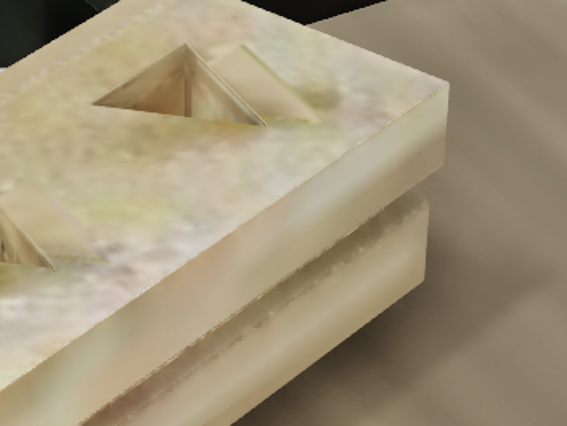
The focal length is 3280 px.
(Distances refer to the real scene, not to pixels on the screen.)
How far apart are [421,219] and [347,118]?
0.030 metres

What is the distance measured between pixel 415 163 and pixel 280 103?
24mm

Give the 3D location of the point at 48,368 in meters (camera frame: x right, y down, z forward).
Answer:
(-0.032, 0.021, 0.448)

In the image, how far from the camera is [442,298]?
537 mm

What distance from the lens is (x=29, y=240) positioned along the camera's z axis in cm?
46.9

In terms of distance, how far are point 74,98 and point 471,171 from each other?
95 mm

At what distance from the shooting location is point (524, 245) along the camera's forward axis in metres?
0.549

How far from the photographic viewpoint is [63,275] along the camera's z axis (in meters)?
0.462

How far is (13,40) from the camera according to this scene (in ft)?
3.486

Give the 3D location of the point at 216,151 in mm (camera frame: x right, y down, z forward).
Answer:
(-10, -9, 488)

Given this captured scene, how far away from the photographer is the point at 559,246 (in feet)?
1.803

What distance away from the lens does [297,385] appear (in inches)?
20.37

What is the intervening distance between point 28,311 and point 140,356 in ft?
0.064

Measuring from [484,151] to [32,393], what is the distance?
0.481 ft

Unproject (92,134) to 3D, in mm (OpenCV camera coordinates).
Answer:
(-28, -12, 490)

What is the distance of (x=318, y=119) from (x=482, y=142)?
0.276 feet

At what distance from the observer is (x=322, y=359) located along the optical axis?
20.58 inches

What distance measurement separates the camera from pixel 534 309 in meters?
0.535
